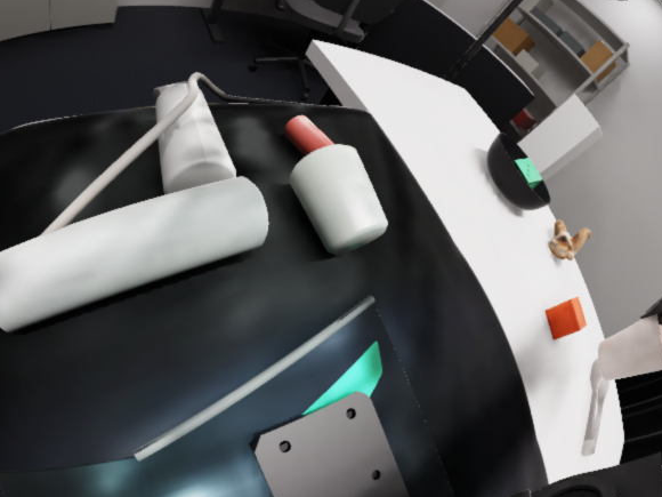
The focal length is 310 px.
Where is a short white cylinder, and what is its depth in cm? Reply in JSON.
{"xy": [322, 176], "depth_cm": 17.3}
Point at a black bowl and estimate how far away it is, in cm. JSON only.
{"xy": [506, 176], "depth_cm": 44.6}
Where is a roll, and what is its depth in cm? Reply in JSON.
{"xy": [51, 274], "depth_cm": 9.6}
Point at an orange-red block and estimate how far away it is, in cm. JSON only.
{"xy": [563, 313], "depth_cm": 36.8}
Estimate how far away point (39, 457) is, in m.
0.086
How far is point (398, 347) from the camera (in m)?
0.194
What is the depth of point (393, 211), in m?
0.253
